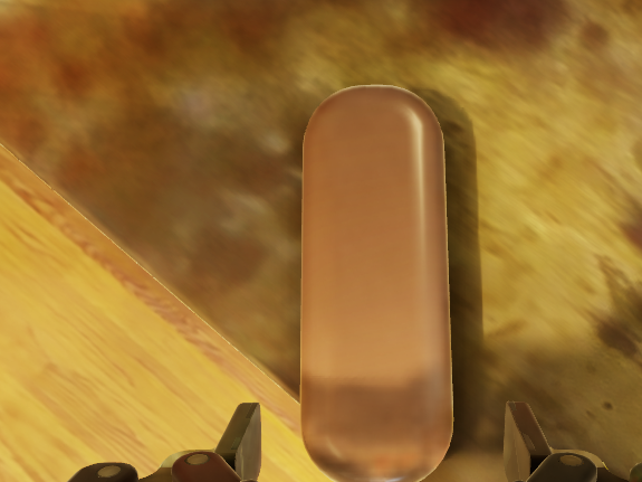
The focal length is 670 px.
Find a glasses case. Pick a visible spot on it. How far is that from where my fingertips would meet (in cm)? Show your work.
Where the fingertips would meet: at (380, 422), depth ≈ 20.9 cm
Glasses case: at (380, 264), depth ≈ 21.9 cm
Ahead = object depth - fingertip depth = 21.9 - 20.9 = 1.0 cm
Right of the fingertips ≈ 0.0 cm
Down from the fingertips ≈ -5.0 cm
Distance = sqrt(ahead^2 + right^2 + down^2) = sqrt(1.0^2 + 0.0^2 + (-5.0)^2) = 5.1 cm
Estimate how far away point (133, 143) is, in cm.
25.9
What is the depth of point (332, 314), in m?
0.216
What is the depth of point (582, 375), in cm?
24.0
